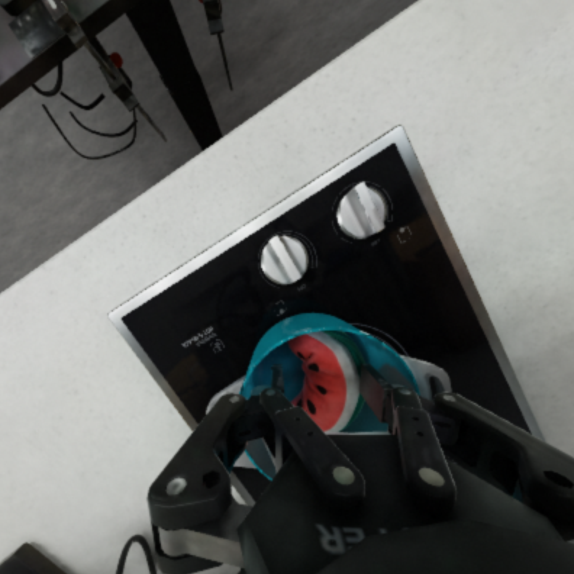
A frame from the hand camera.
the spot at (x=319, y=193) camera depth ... 0.209 meters
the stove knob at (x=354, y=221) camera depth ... 0.206 meters
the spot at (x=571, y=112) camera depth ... 0.227 meters
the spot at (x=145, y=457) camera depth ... 0.207 meters
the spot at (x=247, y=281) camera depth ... 0.206 meters
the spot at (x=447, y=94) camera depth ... 0.219 meters
